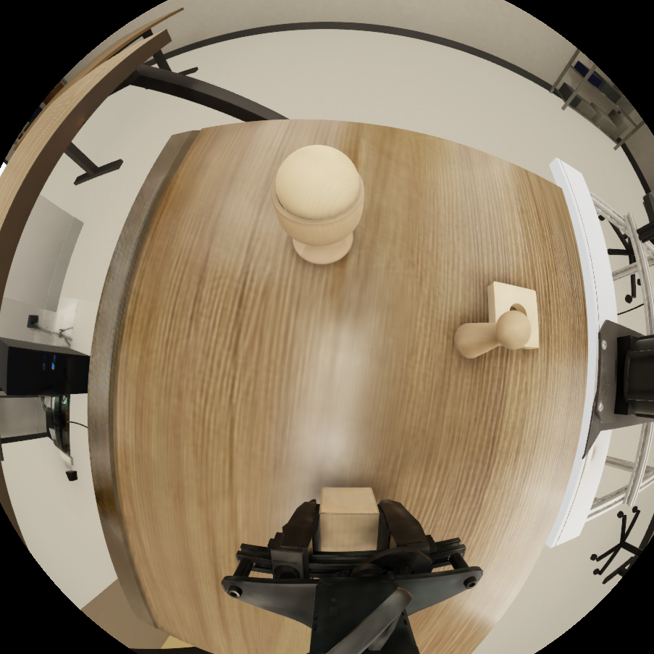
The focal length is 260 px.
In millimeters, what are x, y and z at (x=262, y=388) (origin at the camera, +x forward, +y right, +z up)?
(159, -41, -39)

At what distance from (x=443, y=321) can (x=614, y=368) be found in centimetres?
23.9

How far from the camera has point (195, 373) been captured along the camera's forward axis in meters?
0.16

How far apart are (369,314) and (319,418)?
0.239 feet

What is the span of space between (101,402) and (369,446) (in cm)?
22.8

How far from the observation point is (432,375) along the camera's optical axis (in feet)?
0.51

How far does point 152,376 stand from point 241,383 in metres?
0.08

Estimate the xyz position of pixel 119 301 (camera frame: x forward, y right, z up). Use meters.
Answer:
(0.174, -0.181, 0.024)

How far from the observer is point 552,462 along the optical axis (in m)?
0.14

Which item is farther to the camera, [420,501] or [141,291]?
[141,291]

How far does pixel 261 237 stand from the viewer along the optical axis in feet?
0.58

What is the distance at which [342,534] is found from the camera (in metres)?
0.10

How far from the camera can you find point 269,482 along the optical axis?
0.15m

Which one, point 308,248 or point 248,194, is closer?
point 308,248

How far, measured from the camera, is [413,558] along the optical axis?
0.07 meters

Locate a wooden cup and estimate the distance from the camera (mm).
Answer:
[327,232], 123 mm

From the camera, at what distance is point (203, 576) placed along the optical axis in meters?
0.13
